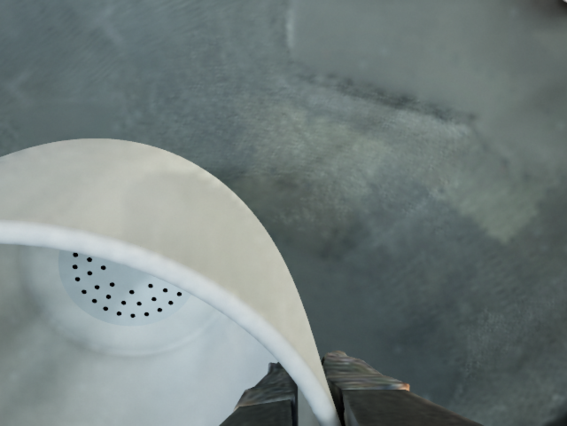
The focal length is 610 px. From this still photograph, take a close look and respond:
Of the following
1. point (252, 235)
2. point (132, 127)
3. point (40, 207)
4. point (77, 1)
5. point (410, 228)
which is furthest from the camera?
point (410, 228)

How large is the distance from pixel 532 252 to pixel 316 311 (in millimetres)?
114

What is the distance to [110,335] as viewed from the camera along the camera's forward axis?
0.741 feet

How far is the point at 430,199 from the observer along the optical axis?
0.293m

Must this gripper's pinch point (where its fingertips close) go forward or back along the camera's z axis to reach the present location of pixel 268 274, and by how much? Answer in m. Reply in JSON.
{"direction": "back", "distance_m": 0.023}

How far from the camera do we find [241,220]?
0.479 ft

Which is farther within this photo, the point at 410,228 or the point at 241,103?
the point at 410,228

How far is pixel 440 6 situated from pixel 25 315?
205mm

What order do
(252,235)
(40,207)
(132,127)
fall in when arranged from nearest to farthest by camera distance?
1. (40,207)
2. (252,235)
3. (132,127)

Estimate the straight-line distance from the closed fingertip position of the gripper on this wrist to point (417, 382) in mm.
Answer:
200

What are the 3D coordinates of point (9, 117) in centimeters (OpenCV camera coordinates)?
(-11.9, -4.1, 26.7)

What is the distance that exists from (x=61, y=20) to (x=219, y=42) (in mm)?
65

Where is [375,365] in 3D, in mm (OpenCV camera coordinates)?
(50, 82, 328)

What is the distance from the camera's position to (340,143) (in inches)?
11.01

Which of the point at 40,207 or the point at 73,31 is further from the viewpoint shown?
the point at 73,31

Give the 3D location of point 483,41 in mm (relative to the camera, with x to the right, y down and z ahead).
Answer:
(88, -75, 266)

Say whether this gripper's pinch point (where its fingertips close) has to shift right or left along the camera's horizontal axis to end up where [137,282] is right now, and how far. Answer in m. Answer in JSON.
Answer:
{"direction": "left", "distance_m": 0.057}

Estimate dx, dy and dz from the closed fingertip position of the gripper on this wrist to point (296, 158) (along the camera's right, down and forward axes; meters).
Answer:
(0.000, -0.065, 0.128)

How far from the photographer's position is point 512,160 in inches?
11.32

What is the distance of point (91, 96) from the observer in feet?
0.872

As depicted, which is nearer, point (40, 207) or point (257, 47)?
point (40, 207)

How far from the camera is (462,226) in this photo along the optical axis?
0.982 ft

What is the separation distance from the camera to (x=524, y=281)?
1.028 feet

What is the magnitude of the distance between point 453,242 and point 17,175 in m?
0.228

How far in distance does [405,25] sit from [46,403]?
0.204 m

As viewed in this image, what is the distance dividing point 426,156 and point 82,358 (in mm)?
172

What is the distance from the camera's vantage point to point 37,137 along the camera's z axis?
0.271 meters
